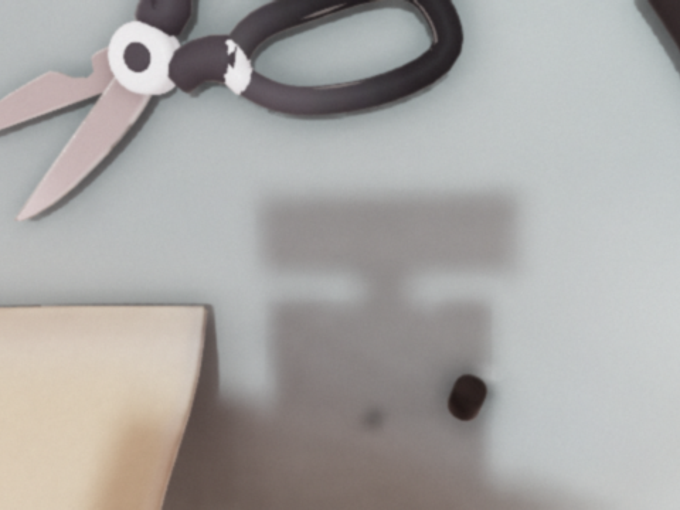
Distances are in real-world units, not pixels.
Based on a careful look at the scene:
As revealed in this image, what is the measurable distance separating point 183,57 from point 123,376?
0.121m

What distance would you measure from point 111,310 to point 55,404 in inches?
1.60

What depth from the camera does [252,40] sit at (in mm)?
208

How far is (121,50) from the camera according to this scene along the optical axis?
21.6 cm

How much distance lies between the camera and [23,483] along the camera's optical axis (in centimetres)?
21.1

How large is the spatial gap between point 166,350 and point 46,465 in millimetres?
56

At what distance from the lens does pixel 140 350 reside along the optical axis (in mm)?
231

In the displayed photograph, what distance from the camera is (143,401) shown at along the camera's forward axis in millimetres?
219

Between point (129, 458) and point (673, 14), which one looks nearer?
point (673, 14)

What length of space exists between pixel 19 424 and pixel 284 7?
7.12 inches

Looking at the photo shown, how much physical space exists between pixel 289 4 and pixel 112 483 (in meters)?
0.176

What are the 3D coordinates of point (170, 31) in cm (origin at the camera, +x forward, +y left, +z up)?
(21.4, 6.1, 8.1)

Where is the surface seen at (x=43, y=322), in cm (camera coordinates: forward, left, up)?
(24.8, 12.3, -2.8)

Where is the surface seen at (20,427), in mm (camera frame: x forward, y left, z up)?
(223, 119, -64)

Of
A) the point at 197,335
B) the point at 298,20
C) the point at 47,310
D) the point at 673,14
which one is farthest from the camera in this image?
the point at 47,310

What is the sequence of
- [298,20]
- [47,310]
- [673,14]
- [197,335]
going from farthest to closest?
[47,310] > [197,335] > [298,20] > [673,14]

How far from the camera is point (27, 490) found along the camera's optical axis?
0.685 feet

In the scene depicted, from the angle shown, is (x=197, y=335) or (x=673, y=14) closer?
(x=673, y=14)

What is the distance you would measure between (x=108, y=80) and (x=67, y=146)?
1.23 inches

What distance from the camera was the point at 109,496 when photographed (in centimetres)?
20.2

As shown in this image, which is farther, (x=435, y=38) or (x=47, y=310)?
(x=47, y=310)

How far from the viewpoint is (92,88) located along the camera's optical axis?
9.00 inches

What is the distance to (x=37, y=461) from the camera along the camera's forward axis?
8.44 inches
